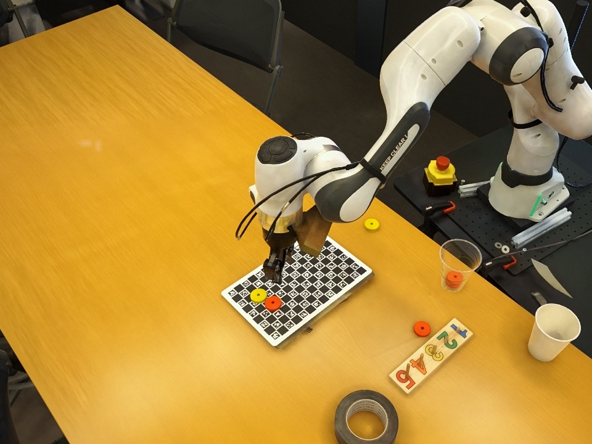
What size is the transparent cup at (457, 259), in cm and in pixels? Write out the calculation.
True span: about 11.3 cm
Edges: (440, 280), (471, 242)
Span in pixels = sqrt((471 - 440)^2 + (280 - 242)^2) = 49 px
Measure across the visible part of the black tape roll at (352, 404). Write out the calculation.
True span: about 11.9 cm
Edges: (334, 416), (397, 416)
Span in pixels = 397 - 334 = 63 px
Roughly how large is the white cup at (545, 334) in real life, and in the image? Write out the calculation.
True span: about 12.6 cm
Edges: (529, 351), (570, 310)
Span in pixels = sqrt((570 - 529)^2 + (351 - 310)^2) = 58 px
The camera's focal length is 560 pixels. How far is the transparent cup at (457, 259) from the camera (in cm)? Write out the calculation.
Distance = focal length * true span / span in pixels = 560 * 11.3 / 49 = 129.1 cm
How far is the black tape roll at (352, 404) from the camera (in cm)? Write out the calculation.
Distance = focal length * true span / span in pixels = 560 * 11.9 / 63 = 105.8 cm
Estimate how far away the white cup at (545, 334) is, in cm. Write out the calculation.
Distance = focal length * true span / span in pixels = 560 * 12.6 / 58 = 121.7 cm
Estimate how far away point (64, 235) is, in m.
1.408
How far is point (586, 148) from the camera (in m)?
1.729
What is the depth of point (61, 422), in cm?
108.6
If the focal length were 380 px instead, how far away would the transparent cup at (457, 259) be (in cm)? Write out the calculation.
Distance = focal length * true span / span in pixels = 380 * 11.3 / 49 = 87.6 cm
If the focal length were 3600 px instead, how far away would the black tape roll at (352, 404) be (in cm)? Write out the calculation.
Distance = focal length * true span / span in pixels = 3600 * 11.9 / 63 = 680.0 cm
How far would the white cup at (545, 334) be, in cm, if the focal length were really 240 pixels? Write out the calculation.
Distance = focal length * true span / span in pixels = 240 * 12.6 / 58 = 52.1 cm
